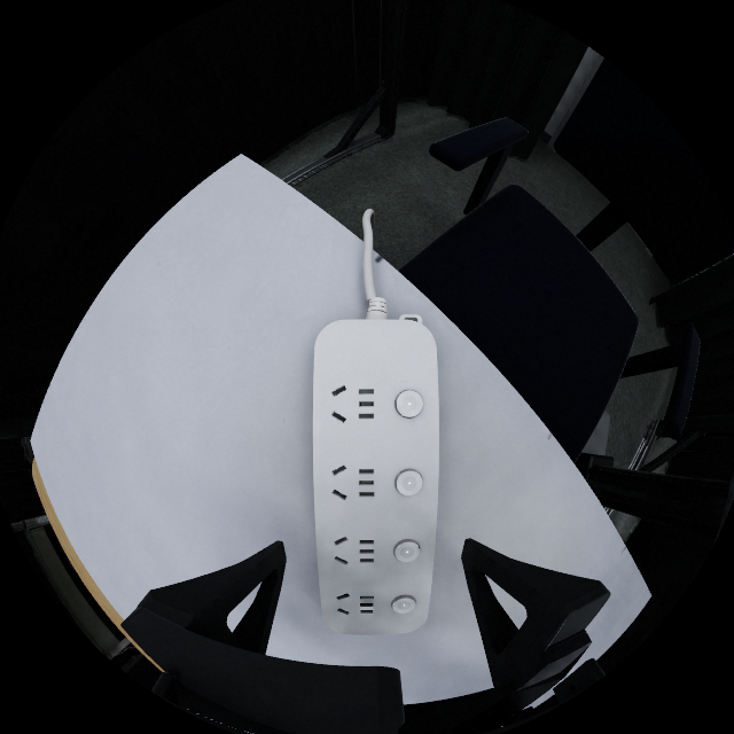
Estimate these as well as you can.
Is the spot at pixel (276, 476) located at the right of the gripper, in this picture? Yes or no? no
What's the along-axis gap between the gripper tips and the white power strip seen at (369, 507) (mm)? around 22 mm
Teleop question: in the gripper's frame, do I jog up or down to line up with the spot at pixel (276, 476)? up
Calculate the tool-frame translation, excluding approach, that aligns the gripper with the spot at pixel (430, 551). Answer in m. 0.032 m to the right, 0.014 m down
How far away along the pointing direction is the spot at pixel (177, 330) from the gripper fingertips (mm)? around 78 mm
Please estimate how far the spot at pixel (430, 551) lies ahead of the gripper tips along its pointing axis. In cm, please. around 1.4 cm
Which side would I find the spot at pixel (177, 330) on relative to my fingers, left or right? left
